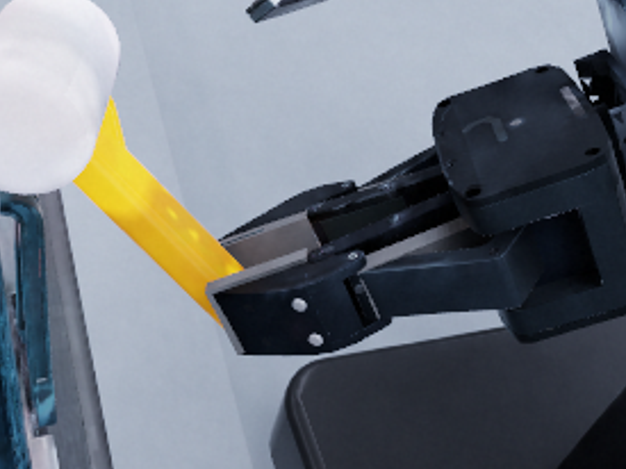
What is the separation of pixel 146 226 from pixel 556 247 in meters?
0.129

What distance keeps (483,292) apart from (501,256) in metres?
0.014

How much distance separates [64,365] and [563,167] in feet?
1.261

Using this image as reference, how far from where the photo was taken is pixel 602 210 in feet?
0.895

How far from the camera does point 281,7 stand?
13.54 inches

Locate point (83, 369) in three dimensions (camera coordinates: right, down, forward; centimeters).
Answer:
(-13.8, 8.1, 57.0)

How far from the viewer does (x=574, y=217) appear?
0.934ft

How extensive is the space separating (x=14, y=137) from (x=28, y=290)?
4.01 inches

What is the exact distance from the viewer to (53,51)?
0.849ft

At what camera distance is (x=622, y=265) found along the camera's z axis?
0.282 meters

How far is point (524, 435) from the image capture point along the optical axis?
1.207 metres

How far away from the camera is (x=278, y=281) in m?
0.305

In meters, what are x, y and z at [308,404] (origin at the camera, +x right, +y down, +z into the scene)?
(-0.007, 0.204, 1.169)

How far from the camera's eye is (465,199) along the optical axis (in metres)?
0.275

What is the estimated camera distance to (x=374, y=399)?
3.917 ft

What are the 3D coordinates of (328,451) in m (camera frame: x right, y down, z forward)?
(0.017, 0.253, 1.134)
